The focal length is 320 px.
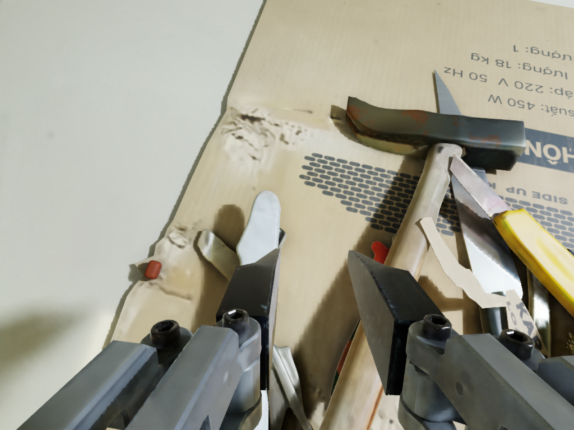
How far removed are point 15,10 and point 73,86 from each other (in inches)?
6.36

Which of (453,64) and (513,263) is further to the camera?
(453,64)

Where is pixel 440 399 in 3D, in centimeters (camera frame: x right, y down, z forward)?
(2.9, 3.6, 6.1)

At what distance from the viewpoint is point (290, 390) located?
0.767 ft

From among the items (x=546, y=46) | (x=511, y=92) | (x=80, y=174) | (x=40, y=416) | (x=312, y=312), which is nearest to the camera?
(x=40, y=416)

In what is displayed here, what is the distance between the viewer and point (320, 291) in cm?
27.7

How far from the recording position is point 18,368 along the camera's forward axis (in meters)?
0.259

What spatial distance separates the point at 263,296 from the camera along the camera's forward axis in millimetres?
79

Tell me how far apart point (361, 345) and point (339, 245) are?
9.5cm

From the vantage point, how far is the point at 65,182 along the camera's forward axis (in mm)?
321

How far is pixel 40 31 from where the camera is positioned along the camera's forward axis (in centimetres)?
39.7

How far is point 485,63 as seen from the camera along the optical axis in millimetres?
377

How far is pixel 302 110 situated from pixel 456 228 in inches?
7.82

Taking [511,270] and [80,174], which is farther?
[80,174]

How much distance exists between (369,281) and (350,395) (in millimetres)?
150

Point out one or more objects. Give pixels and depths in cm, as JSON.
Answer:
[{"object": "wooden handled hammer", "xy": [490, 150], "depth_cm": 30.1}, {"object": "beige torn cardboard scrap", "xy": [448, 261], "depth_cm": 25.5}, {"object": "yellow box cutter", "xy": [560, 258], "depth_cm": 26.4}]

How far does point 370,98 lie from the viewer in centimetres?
35.5

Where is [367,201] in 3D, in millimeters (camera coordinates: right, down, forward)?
(79, -13, 309)
